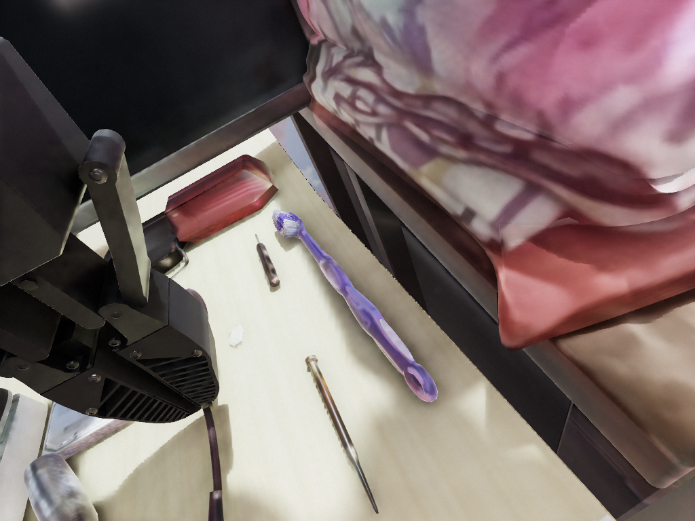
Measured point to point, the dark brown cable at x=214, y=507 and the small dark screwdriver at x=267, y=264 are 15.3 cm apart.
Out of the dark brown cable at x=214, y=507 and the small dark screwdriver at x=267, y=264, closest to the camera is the dark brown cable.
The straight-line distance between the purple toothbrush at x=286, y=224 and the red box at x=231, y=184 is 8.6 cm.
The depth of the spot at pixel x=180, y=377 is 15.4 cm.
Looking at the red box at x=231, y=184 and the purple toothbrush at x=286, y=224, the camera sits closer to the purple toothbrush.
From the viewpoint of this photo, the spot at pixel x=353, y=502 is 15.4 cm away.
